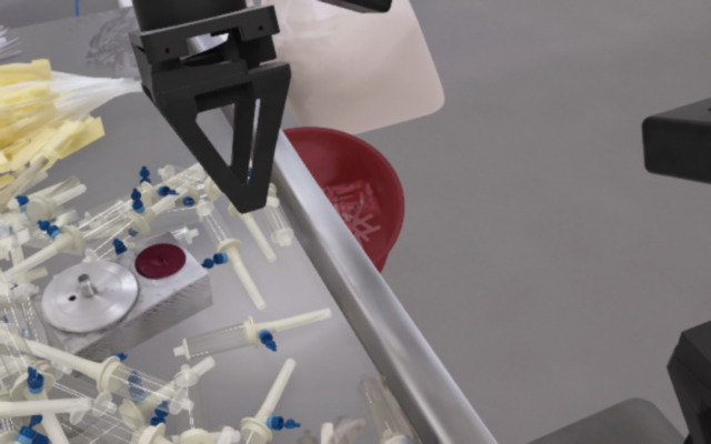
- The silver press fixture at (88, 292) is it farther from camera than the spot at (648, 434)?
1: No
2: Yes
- 1: No
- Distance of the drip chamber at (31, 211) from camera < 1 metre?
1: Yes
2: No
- 1: Yes
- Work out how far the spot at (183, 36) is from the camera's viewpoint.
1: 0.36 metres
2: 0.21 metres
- 1: 0.36 metres
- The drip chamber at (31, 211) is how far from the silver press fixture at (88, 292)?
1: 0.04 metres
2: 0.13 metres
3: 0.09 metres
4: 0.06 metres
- 3: 0.09 metres
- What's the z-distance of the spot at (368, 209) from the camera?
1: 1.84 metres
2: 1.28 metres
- 1: 1.84 metres
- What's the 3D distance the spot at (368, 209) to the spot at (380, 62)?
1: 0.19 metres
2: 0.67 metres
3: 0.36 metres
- 3: 0.36 metres
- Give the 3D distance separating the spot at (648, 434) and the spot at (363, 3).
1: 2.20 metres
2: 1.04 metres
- 2: 1.04 metres
